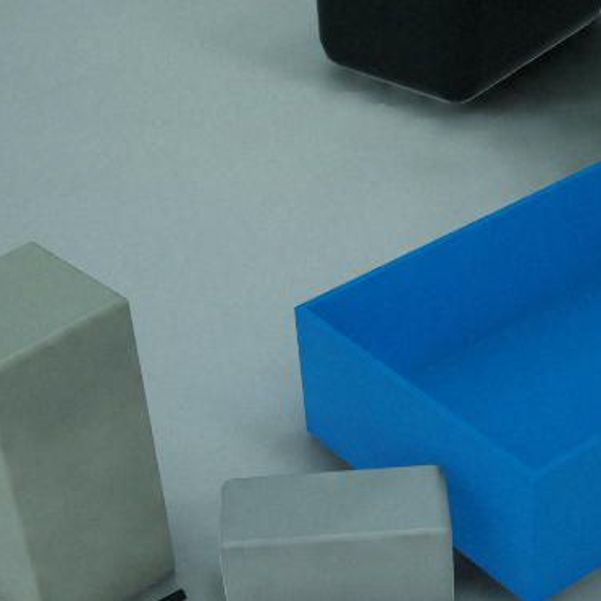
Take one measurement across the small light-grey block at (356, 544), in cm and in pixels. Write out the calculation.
Real size ≈ 8.7 cm
Edge pixels: (220, 554), (452, 537)
Size in the image = √((452 - 220)² + (554 - 537)²) = 233 px
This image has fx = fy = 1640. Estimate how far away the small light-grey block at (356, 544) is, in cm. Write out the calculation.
Distance = focal length × real size / size in the image = 1640 × 8.7 / 233 = 61.2 cm
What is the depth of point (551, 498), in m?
0.61
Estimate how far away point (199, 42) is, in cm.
104.6
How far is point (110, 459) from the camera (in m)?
0.61
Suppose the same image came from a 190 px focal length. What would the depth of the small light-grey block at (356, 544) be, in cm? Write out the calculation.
Distance = focal length × real size / size in the image = 190 × 8.7 / 233 = 7.1 cm
